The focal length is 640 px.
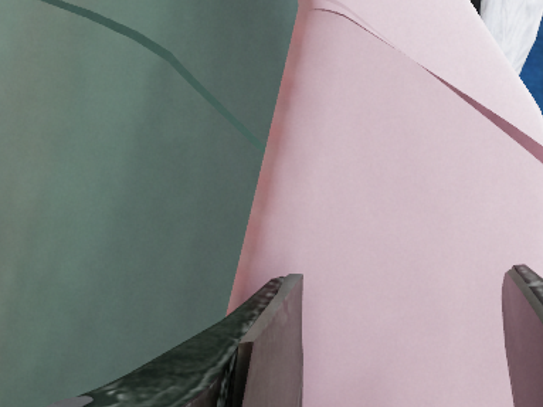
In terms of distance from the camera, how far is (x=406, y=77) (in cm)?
16.4

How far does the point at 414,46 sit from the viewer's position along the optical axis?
0.17 metres

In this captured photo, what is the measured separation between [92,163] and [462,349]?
11.3 cm

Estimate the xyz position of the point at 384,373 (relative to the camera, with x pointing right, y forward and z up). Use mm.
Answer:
(28, 150, -41)

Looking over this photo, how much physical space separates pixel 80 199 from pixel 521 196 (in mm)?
131

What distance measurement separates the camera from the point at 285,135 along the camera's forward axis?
140 millimetres

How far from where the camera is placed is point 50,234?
18.3 cm

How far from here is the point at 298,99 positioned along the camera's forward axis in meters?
0.14

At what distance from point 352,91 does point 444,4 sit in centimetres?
7.5

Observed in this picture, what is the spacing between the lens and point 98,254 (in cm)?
18.8

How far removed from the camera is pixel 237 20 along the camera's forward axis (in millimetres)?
246

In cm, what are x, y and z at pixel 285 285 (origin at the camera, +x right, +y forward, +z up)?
(0.3, 12.7, -1.6)

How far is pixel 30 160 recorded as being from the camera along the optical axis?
185 mm

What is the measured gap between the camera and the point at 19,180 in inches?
7.21

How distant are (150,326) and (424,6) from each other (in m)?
0.13

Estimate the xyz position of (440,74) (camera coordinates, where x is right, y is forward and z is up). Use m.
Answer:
(0.048, 0.175, 0.036)
